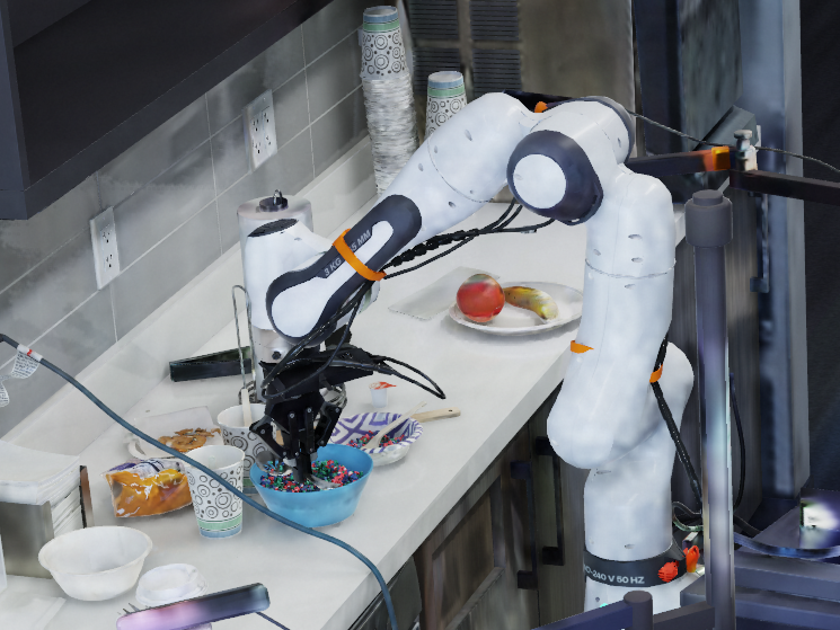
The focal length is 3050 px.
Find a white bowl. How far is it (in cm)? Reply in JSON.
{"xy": [85, 562], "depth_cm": 420.5}
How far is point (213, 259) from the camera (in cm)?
501.4
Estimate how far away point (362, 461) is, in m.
4.34
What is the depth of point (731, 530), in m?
3.49
